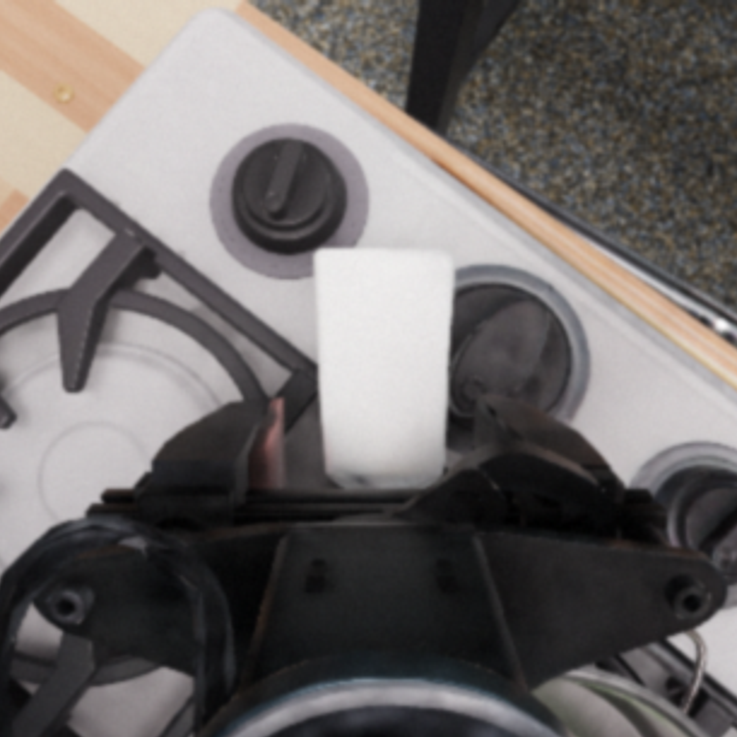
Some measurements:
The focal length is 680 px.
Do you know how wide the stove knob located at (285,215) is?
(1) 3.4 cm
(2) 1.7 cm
(1)
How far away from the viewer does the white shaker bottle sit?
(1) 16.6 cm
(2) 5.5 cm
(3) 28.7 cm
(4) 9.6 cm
(1)
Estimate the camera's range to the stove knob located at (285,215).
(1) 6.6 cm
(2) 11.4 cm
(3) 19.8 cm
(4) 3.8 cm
(3)
